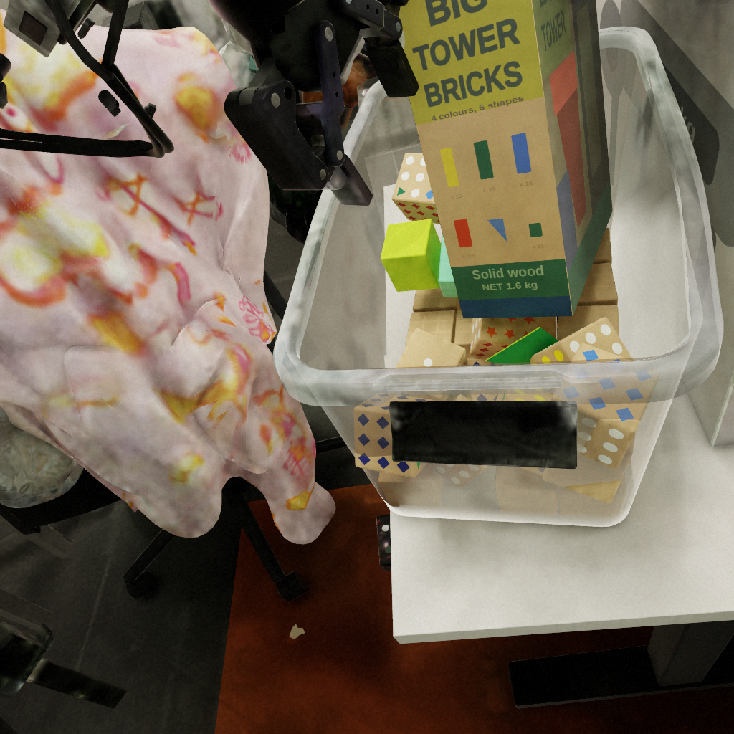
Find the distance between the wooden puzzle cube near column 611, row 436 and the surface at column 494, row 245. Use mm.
181
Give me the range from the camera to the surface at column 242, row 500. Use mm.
1353
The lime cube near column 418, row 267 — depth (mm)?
615
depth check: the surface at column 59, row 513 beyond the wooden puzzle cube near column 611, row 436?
Yes.
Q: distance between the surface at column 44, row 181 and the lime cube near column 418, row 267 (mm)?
355
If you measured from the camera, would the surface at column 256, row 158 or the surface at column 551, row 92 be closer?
surface at column 551, row 92
